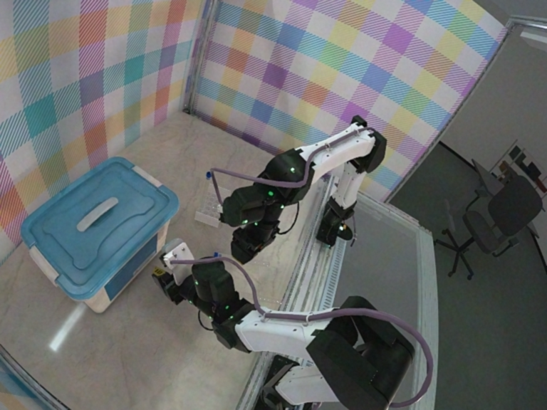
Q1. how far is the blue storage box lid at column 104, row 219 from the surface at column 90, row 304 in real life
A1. 7.2 inches

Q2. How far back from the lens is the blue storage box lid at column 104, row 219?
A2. 19.5 inches

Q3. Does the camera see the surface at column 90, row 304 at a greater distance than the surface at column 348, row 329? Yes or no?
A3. yes

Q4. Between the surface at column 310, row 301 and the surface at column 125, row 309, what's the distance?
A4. 19.6 inches

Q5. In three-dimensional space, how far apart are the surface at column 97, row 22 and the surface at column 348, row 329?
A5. 31.9 inches

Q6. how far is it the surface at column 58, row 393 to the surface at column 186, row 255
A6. 17.9 inches

